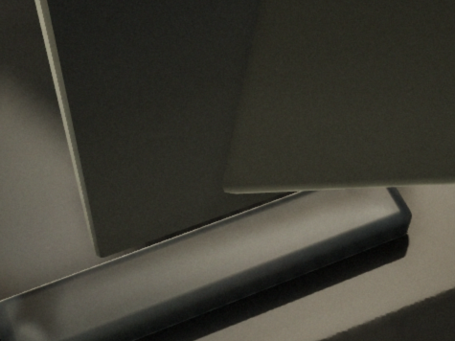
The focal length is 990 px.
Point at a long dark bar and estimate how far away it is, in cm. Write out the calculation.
Location: (61, 335)
Endpoints: (189, 231), (217, 308)
Size in pixels = sqrt((217 - 189)^2 + (308 - 231)^2) = 82 px
Actual size: about 3.3 cm
Depth = focal length * actual size / size in pixels = 990 * 3.3 / 82 = 39.8 cm
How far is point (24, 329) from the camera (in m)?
0.368
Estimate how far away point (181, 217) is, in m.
0.324
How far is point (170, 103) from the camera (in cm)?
22.8
